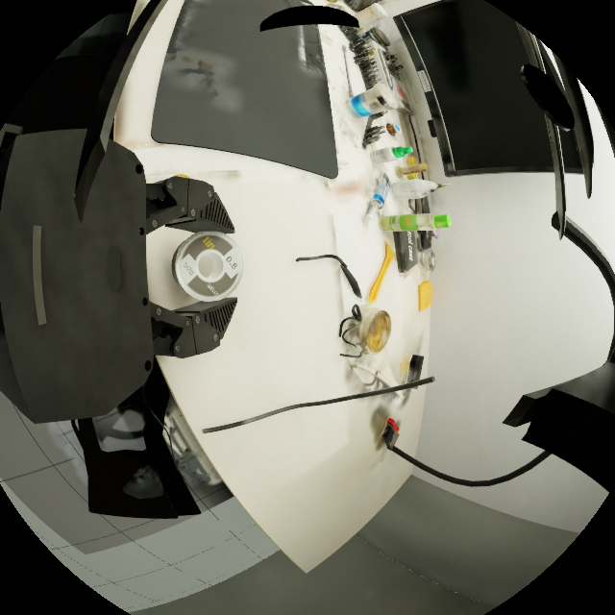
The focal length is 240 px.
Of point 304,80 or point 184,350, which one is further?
point 304,80

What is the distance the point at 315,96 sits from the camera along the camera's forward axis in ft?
0.92

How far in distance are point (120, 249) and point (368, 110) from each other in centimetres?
44.0

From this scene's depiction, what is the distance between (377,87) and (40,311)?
45.9 centimetres

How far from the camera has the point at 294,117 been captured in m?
0.27

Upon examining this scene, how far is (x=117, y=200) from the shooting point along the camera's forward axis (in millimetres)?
53

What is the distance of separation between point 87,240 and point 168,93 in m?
0.26

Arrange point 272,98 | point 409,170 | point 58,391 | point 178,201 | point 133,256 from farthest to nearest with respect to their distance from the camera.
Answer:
point 409,170 → point 272,98 → point 178,201 → point 133,256 → point 58,391

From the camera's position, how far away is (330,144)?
1.021ft

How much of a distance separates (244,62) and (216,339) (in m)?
0.35

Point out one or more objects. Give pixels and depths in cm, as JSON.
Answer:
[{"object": "solder wire spool", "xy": [225, 270], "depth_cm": 18.7}, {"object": "small glue tube", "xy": [381, 192], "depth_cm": 38.2}, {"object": "flux jar", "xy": [374, 321], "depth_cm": 38.0}, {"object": "black case", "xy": [405, 261], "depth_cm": 45.5}, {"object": "translucent squeeze bottle", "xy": [403, 186], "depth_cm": 40.7}, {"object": "green alcohol bottle", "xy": [406, 222], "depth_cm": 37.0}]

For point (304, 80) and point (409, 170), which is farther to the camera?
point (409, 170)

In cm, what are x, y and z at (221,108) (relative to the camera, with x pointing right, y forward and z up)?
(-9.9, 20.3, 22.9)

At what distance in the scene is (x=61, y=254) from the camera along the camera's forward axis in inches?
1.41

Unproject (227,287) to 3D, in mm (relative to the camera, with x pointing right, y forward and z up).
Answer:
(-65, 191, 16)

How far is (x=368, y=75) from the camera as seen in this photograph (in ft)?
1.10

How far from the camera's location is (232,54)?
186 mm

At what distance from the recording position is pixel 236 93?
0.684 ft
